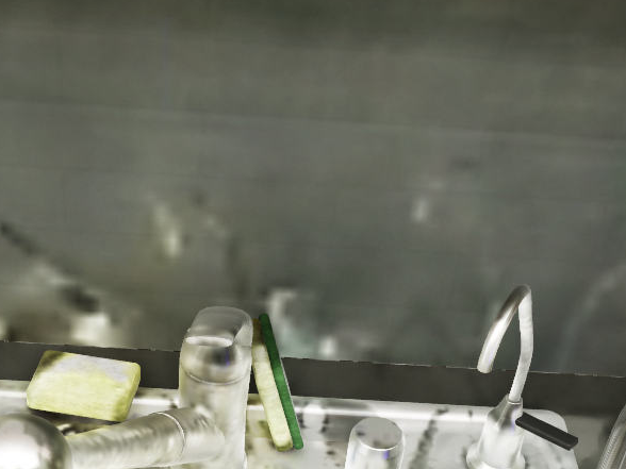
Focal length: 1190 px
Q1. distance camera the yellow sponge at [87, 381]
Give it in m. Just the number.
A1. 0.873

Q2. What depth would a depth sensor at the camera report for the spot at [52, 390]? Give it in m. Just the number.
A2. 0.861

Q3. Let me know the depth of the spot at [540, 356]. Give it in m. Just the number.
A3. 0.958

